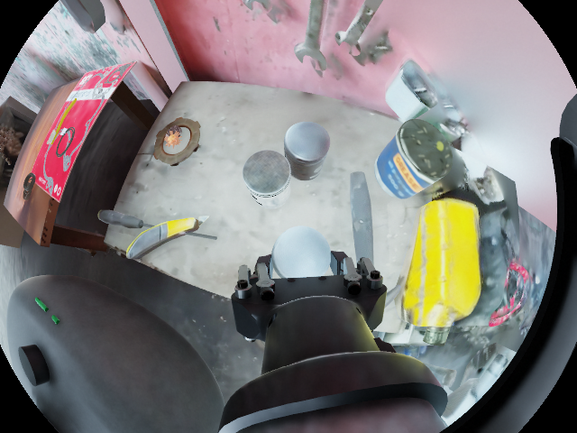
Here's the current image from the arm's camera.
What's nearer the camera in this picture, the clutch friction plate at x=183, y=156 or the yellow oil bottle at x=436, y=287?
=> It looks like the yellow oil bottle is nearer.
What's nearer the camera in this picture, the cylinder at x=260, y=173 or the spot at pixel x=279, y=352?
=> It looks like the spot at pixel x=279, y=352 is nearer.
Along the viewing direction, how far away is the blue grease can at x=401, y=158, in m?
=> It's roughly 0.231 m from the lens.
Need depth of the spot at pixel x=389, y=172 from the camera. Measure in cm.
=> Looks like 27.2 cm.
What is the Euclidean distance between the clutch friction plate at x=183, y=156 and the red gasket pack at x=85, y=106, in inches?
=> They're about 10.7 in apart.
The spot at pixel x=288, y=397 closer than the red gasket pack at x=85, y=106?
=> Yes.
